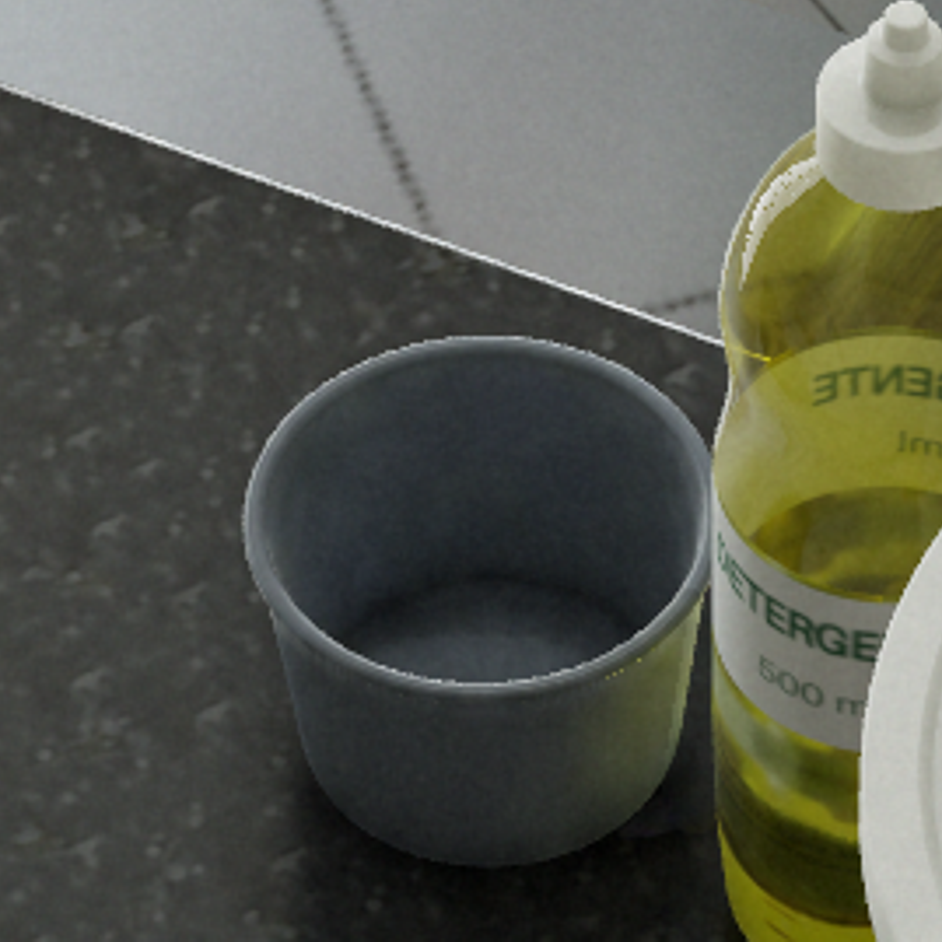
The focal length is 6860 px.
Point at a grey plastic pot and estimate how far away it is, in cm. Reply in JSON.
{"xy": [386, 516], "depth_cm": 133.2}
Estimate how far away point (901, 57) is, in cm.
112.4
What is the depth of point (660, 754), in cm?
130.2
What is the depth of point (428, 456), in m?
1.327
